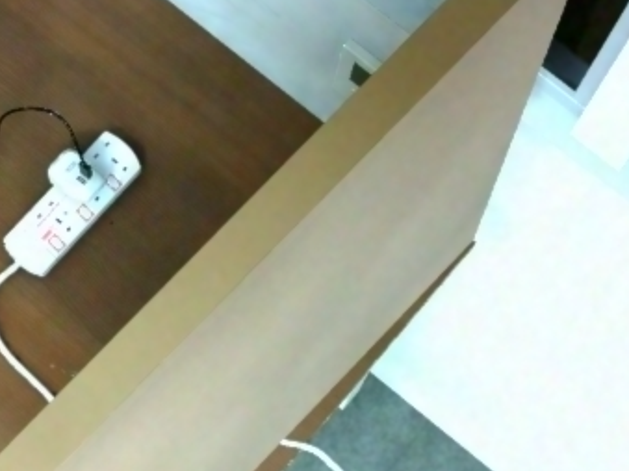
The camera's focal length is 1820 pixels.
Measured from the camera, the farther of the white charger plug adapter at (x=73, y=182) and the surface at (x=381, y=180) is the white charger plug adapter at (x=73, y=182).
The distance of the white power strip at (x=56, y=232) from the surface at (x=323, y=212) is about 0.8 metres.
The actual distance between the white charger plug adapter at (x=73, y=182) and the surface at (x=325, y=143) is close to 0.8 metres.
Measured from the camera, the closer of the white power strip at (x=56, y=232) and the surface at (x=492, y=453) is the white power strip at (x=56, y=232).
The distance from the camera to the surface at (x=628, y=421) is 2.5 metres.
